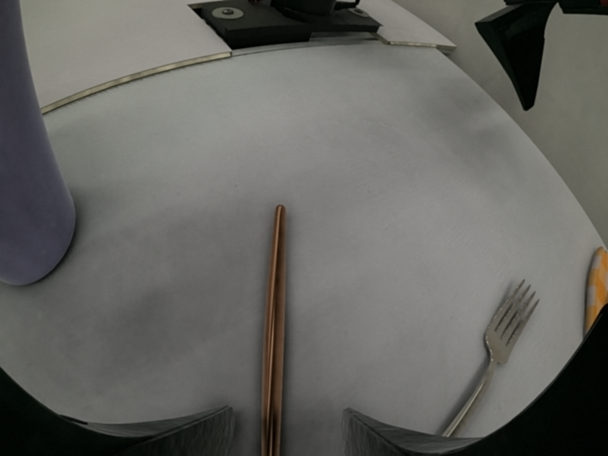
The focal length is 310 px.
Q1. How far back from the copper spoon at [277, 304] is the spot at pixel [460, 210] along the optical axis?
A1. approximately 75 millimeters

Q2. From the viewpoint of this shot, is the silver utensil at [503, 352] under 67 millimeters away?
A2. no

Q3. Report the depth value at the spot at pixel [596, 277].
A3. approximately 210 millimeters

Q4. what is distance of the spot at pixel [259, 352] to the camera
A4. approximately 128 millimeters

